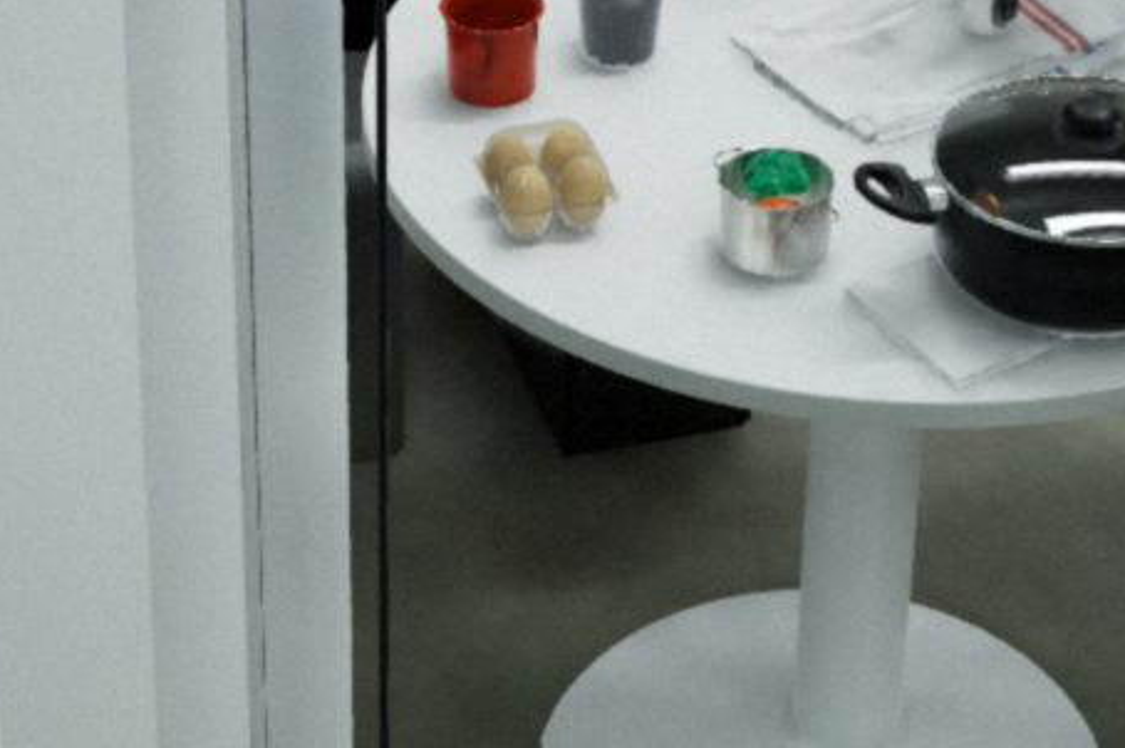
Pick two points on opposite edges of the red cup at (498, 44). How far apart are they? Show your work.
Real size ≈ 7.7 cm
Edges: (446, 44), (537, 44)
Size in pixels = 537 - 446 = 91 px
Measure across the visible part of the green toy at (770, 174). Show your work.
Real size ≈ 5.0 cm
Edges: (743, 179), (804, 169)
Size in pixels = √((804 - 743)² + (179 - 169)²) = 62 px
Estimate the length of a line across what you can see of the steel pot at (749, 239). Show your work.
Real size ≈ 9.1 cm
Edges: (719, 216), (832, 206)
Size in pixels = √((832 - 719)² + (216 - 206)²) = 113 px
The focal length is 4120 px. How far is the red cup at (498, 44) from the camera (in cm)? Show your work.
Depth = focal length · real size / size in pixels = 4120 · 7.7 / 91 = 348.6 cm
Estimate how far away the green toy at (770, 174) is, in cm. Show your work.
Depth = focal length · real size / size in pixels = 4120 · 5.0 / 62 = 332.3 cm
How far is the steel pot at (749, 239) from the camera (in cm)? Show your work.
Depth = focal length · real size / size in pixels = 4120 · 9.1 / 113 = 331.8 cm
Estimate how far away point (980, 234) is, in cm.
319.4
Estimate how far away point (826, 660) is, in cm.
380.0
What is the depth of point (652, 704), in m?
3.910
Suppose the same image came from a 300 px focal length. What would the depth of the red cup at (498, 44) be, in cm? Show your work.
Depth = focal length · real size / size in pixels = 300 · 7.7 / 91 = 25.4 cm
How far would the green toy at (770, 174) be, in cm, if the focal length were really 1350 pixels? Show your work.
Depth = focal length · real size / size in pixels = 1350 · 5.0 / 62 = 108.9 cm
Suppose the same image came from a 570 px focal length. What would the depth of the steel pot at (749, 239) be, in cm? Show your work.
Depth = focal length · real size / size in pixels = 570 · 9.1 / 113 = 45.9 cm
